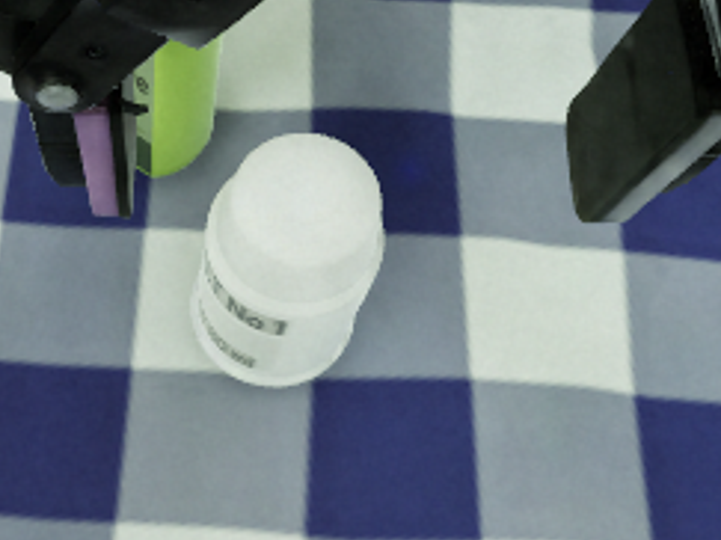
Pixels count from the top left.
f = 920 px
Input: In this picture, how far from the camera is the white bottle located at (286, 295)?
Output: 20 cm
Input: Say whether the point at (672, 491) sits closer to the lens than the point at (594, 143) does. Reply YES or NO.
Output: NO
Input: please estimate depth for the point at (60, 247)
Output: 25 cm
